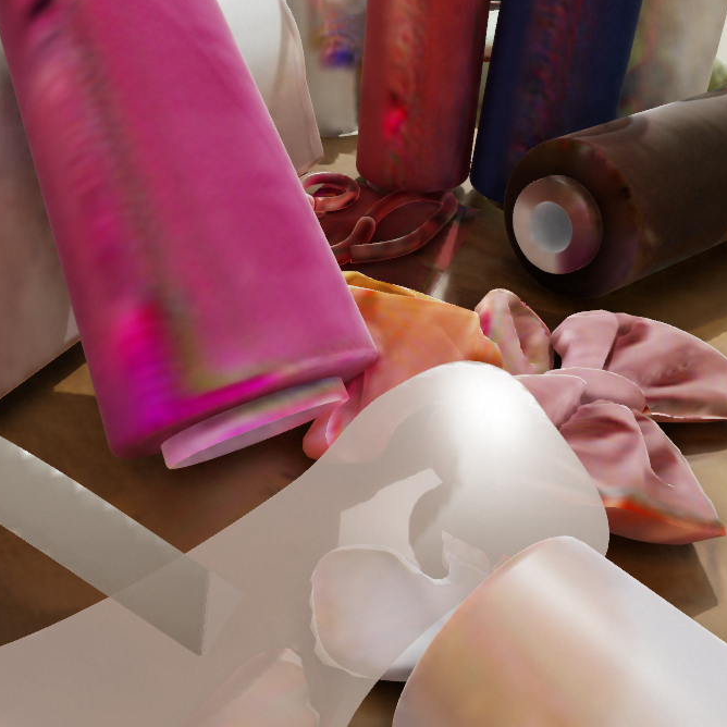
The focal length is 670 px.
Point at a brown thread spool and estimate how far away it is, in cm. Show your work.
Location: (691, 187)
Endpoints: (618, 118), (664, 268)
Span in pixels = √((664 − 618)² + (268 − 118)²) = 157 px
Physical span ≈ 4.8 cm
Depth = focal length × physical span / span in pixels = 670 × 4.8 / 157 = 20.5 cm
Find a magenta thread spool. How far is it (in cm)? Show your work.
Location: (124, 59)
Endpoints: (50, 223), (277, 132)
Span in pixels = √((277 − 50)² + (223 − 132)²) = 245 px
Physical span ≈ 4.8 cm
Depth = focal length × physical span / span in pixels = 670 × 4.8 / 245 = 13.1 cm
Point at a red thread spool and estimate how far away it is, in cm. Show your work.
Location: (414, 145)
Endpoints: (364, 37), (485, 45)
Span in pixels = √((485 − 364)² + (45 − 37)²) = 121 px
Physical span ≈ 4.5 cm
Depth = focal length × physical span / span in pixels = 670 × 4.5 / 121 = 24.9 cm
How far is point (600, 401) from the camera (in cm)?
15.5
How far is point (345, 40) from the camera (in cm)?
32.1
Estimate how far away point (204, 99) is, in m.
0.13
